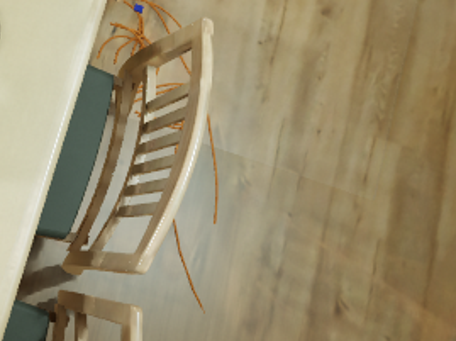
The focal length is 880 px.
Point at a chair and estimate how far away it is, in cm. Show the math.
Position in the image: (187, 39)
Opposite edges: (93, 269), (165, 35)
Span in pixels = √((165 - 93)² + (269 - 35)²) = 245 px
True span ≈ 47.5 cm
Depth = focal length × true span / span in pixels = 880 × 47.5 / 245 = 170.6 cm
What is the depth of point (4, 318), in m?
1.485
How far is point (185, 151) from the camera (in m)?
1.526
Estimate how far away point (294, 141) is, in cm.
249.7
